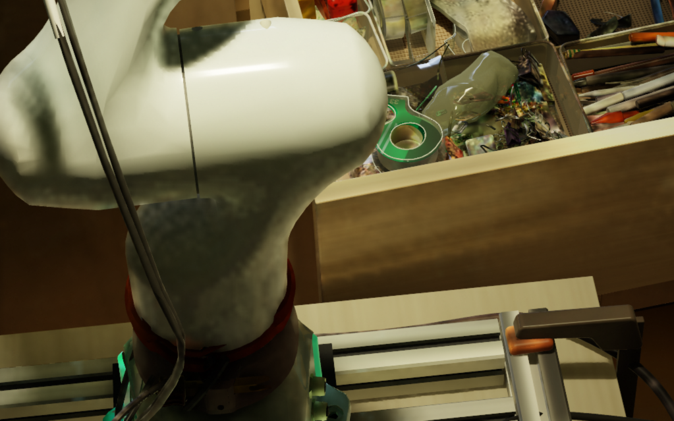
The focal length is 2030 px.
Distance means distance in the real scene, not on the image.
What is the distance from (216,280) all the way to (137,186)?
110 millimetres

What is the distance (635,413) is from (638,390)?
36mm

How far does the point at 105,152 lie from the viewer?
1.254 m

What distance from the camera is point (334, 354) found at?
64.04 inches

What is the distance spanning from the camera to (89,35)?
1.232m

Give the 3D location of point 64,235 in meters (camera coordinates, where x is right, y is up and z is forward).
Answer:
(-0.291, -0.027, 2.170)

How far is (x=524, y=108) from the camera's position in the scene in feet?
6.160

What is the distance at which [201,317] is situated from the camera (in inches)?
54.23

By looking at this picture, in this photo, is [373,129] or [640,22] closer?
[373,129]

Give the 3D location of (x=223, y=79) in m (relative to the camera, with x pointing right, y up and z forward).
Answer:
(-0.070, 0.081, 1.258)

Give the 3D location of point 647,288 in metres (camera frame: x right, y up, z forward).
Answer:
(0.379, -0.095, 2.478)

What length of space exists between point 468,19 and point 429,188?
33.0 centimetres

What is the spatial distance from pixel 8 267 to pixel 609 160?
779 millimetres

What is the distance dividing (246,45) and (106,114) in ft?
0.325

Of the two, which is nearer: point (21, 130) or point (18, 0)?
point (21, 130)

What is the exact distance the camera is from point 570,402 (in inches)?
64.15

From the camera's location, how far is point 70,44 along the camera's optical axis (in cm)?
124.1

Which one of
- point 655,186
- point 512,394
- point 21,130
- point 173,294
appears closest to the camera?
point 21,130

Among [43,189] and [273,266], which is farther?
[273,266]

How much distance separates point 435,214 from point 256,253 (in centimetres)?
36.7

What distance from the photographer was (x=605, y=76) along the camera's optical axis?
1.890m

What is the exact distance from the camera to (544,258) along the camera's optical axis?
5.773 feet

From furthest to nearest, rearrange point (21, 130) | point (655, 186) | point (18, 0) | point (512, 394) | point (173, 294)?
point (18, 0) > point (655, 186) > point (512, 394) > point (173, 294) > point (21, 130)
